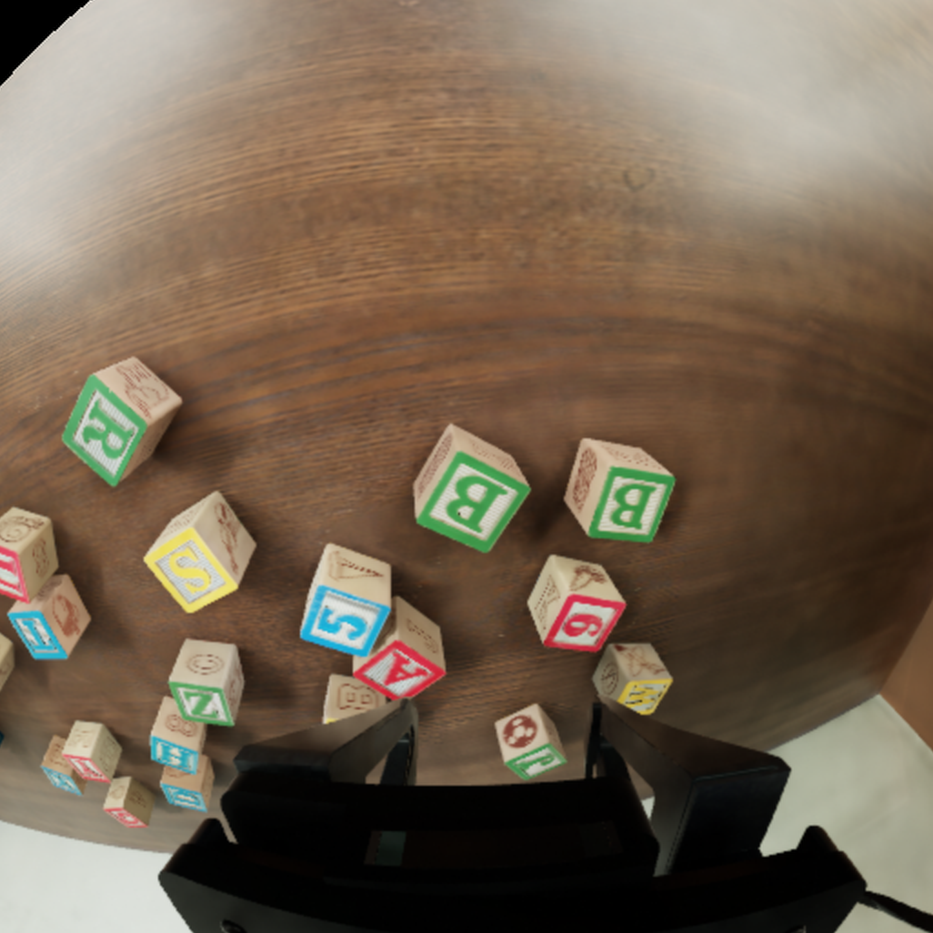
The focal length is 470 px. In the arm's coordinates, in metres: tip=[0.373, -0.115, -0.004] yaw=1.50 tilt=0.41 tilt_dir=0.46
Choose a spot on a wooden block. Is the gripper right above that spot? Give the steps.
Wooden block: pixel (200, 555)
Going straight down, the gripper lands at: (469, 575)
Offset right in the image ≈ -0.103 m
Offset up in the image ≈ 0.043 m
Image right, in the arm's axes = (cos(yaw), sin(yaw)) = (cos(1.50), sin(1.50)) = (0.071, 0.997)
Image up, in the arm's axes = (-sin(yaw), cos(yaw)) = (-0.997, 0.071)
Move = offset right · image right + offset up · image up = -0.103 · (0.071, 0.997) + 0.043 · (-0.997, 0.071) = (-0.050, -0.100) m
Goal = tip + move = (0.373, -0.115) + (-0.050, -0.100) = (0.323, -0.215) m
Length of the move = √((-0.050)² + (-0.100)²) = 0.112 m
Lined up (within 0.02 m)? 0.112 ≥ 0.02, so no
